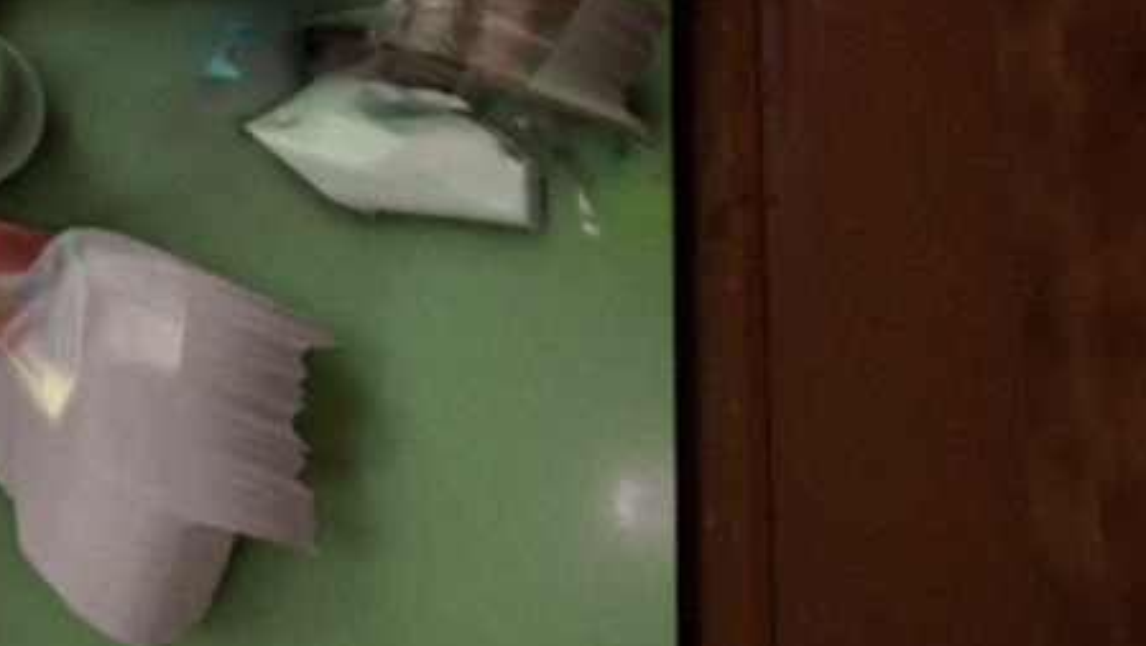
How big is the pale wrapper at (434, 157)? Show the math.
Actual size ≈ 16.5 cm
Edges: (243, 125), (540, 176)
Apparent size = √((540 − 243)² + (176 − 125)²) = 301 px
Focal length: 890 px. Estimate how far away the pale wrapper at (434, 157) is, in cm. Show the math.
Distance from the camera = focal length × actual size ÷ apparent size = 890 × 16.5 ÷ 301 = 48.8 cm
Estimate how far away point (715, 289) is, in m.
0.499
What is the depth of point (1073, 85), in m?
0.193
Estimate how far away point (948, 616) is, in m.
0.264
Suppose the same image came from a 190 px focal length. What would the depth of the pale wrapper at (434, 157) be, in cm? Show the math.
Distance from the camera = focal length × actual size ÷ apparent size = 190 × 16.5 ÷ 301 = 10.4 cm
